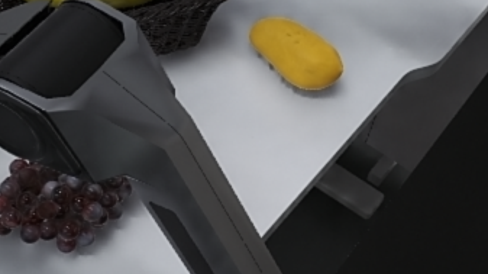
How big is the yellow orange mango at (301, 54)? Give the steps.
Actual span ≈ 11.1 cm
Opposite edges: (265, 18), (331, 85)
Span in the image = √((331 − 265)² + (85 − 18)²) = 94 px
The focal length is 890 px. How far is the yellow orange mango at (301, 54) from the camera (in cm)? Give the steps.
Distance from the camera = focal length × actual span ÷ span in the image = 890 × 11.1 ÷ 94 = 105.1 cm
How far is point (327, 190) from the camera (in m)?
1.860
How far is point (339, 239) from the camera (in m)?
1.821
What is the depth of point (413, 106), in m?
1.785
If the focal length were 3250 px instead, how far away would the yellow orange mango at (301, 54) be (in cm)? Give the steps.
Distance from the camera = focal length × actual span ÷ span in the image = 3250 × 11.1 ÷ 94 = 383.8 cm
